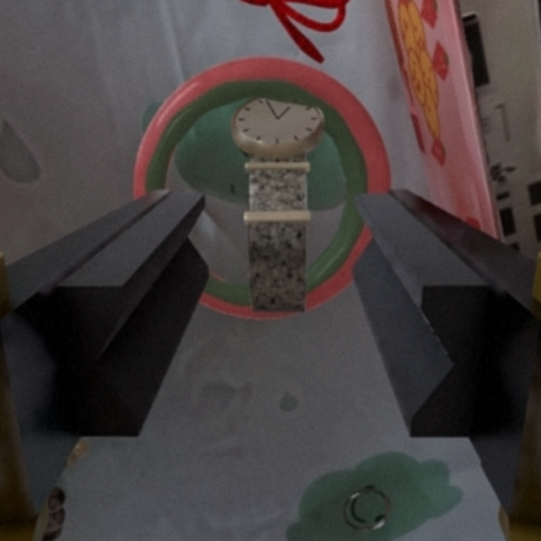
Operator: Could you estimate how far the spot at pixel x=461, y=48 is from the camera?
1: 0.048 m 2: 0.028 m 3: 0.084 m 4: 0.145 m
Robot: 4
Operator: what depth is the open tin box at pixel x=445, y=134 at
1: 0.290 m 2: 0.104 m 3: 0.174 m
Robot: 3
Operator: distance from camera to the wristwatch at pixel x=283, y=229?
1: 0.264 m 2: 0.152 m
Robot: 2
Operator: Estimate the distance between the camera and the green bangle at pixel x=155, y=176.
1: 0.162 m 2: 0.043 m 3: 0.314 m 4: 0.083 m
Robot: 1
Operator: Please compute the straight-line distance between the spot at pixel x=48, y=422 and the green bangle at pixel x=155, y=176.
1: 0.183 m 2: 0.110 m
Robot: 2
